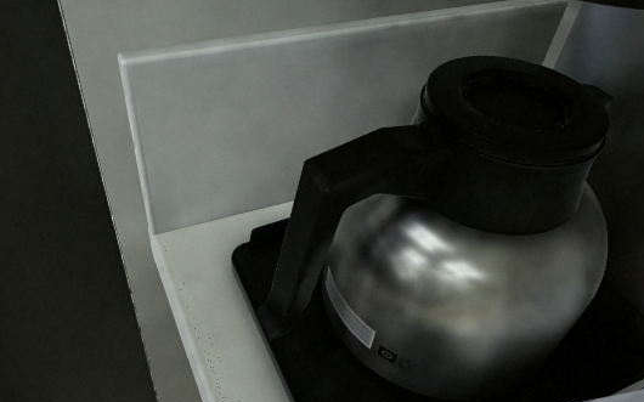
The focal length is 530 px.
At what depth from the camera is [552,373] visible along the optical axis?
1.164 feet

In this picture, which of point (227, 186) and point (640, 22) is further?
point (227, 186)

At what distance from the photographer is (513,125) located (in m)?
0.27

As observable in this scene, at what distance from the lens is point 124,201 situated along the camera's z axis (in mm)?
409

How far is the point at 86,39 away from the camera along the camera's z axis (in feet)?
1.05

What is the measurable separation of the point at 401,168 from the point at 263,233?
0.614ft

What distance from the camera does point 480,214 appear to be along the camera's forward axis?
267 millimetres

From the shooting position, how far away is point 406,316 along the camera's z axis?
28.6 centimetres

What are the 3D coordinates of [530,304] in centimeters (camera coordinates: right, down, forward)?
(10.5, 5.2, 26.9)

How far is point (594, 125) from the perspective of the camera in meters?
0.26

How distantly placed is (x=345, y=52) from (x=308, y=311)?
192mm

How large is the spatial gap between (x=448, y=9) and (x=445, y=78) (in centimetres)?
17.4

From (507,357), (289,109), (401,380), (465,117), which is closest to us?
(465,117)

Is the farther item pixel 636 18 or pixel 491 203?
pixel 636 18

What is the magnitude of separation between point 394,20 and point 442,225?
200mm

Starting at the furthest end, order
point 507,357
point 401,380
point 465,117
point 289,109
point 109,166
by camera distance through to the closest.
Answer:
point 289,109
point 109,166
point 401,380
point 507,357
point 465,117

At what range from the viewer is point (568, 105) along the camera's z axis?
28.1 centimetres

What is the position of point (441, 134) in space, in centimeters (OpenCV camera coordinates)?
(5.7, -3.2, 26.0)

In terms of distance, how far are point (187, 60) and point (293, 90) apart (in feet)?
0.28

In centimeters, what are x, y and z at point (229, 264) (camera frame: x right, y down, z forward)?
(-7.4, 5.0, 41.3)

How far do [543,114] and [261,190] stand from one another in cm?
24.0

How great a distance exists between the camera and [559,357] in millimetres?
365

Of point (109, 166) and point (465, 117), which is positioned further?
point (109, 166)
